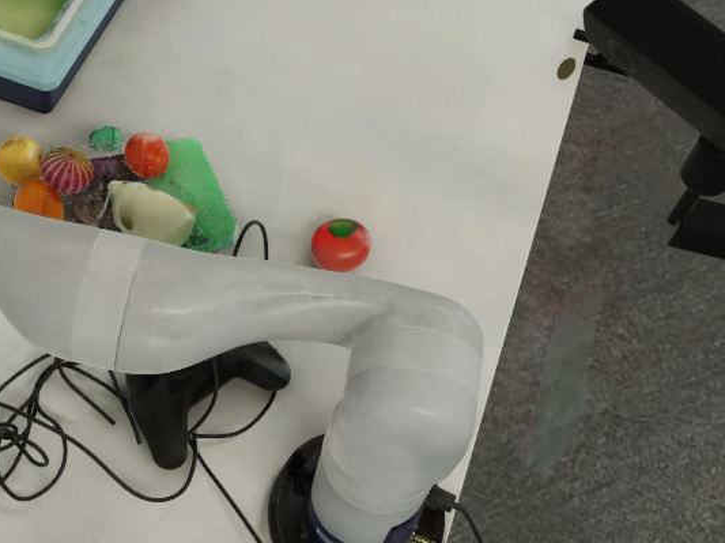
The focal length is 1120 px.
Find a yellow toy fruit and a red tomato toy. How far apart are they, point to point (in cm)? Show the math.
Yellow toy fruit: at (12, 165), depth ≈ 111.9 cm
Red tomato toy: at (333, 255), depth ≈ 111.9 cm
Difference in the image plane ≈ 33.2 cm
Depth difference = 111.9 − 111.9 = 0.0 cm
Total distance = √(difference in the image plane² + depth difference²) = √(33.2² + 0.0²) = 33.2 cm
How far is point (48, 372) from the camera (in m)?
1.052
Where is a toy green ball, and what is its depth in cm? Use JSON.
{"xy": [112, 146], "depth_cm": 114.5}
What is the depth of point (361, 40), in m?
1.320
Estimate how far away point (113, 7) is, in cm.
129.8
